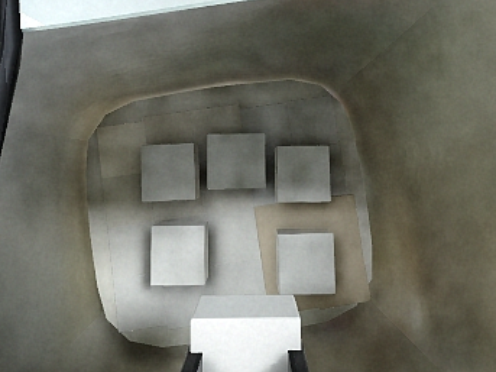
the block at (162, 178) how wide
Report lengths in inches.
2 inches wide.
What's the depth to the block at (162, 178), in inches?
It's roughly 12 inches from the lens.
How far apart, point to point, are the white block at (252, 340) and the block at (162, 178), in inches?
approx 7 inches
distance from camera to the white block at (252, 340), in inches?
I'd say 6 inches.
